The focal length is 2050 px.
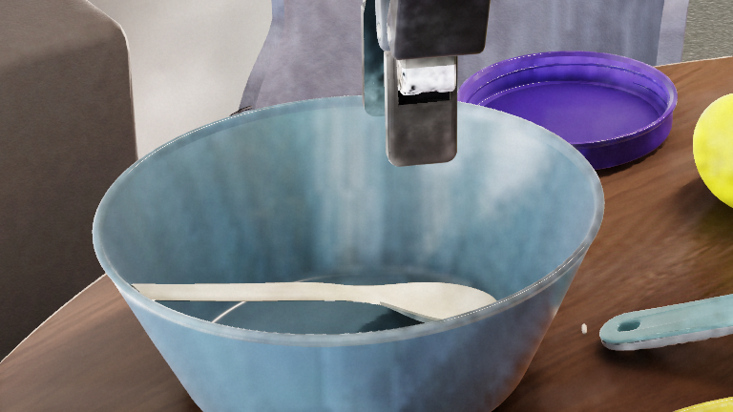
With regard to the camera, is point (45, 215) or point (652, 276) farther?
point (45, 215)

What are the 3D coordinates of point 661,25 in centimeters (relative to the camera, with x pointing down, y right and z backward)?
(-18.3, 29.9, -207.7)

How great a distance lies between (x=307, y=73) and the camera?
2384 millimetres

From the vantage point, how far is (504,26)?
7.803 feet

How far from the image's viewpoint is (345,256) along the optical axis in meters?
0.778

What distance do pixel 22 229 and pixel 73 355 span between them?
4.203 ft

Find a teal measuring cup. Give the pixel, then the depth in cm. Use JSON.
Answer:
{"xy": [672, 322], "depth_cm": 71.4}

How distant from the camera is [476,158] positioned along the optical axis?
2.491 feet

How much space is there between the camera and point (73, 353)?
747 millimetres

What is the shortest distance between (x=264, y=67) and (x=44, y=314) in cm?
44.7

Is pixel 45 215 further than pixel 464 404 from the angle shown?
Yes

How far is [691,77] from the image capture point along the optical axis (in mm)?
926

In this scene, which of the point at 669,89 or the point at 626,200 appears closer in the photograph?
the point at 626,200

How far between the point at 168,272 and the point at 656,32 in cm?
149.0

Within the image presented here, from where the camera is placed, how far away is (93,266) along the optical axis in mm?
2073

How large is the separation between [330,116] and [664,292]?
14.1 cm

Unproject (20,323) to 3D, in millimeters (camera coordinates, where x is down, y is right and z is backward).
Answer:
(118, -345, -2044)

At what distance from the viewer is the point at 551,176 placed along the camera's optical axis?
2.400 ft

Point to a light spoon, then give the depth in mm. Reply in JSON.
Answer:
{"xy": [430, 304], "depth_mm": 749}
